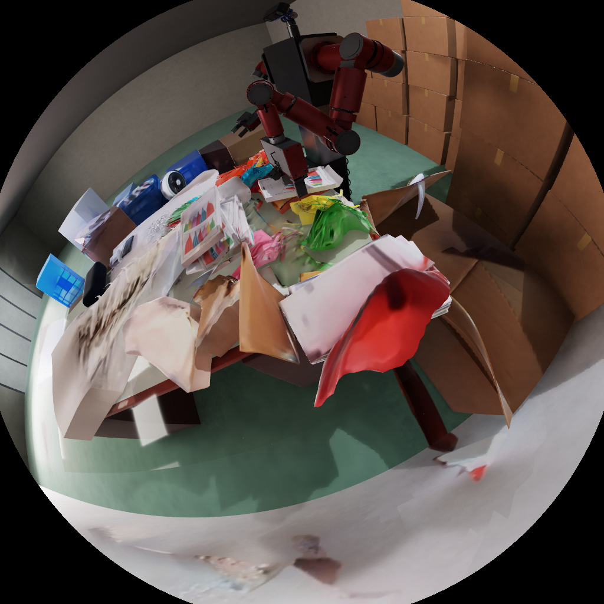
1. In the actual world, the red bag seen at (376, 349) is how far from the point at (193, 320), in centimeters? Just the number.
48.8
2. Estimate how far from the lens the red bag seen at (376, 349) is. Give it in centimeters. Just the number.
28.3
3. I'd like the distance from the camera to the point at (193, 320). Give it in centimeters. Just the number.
56.0
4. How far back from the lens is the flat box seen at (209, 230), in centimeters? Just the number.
58.3
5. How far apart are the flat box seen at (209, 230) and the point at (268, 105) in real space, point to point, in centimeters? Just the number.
38.1
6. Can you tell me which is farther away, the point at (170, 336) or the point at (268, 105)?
point at (170, 336)
